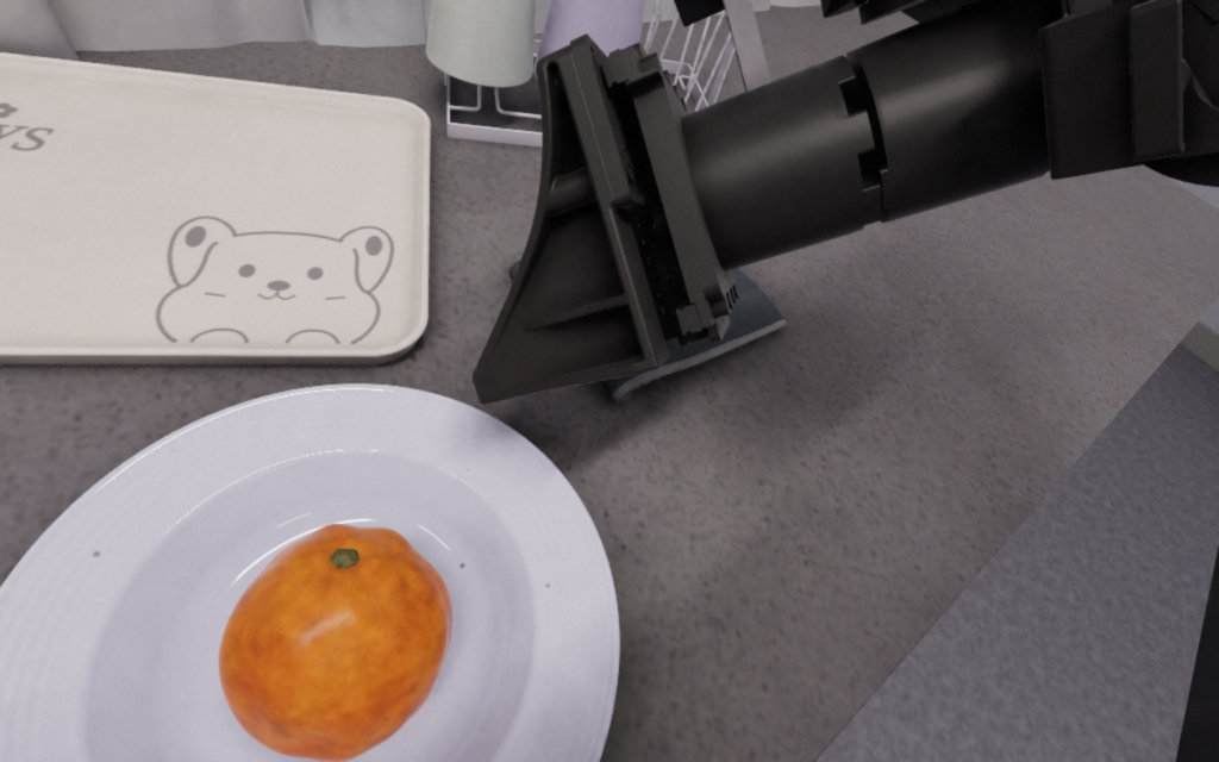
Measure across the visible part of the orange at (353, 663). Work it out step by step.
Real span ≈ 7.1 cm
Opposite edges: (261, 571), (409, 719)
Apparent span = √((409 - 261)² + (719 - 571)²) = 209 px
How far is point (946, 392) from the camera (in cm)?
43.1
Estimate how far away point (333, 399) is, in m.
0.280
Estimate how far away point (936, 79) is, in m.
0.168
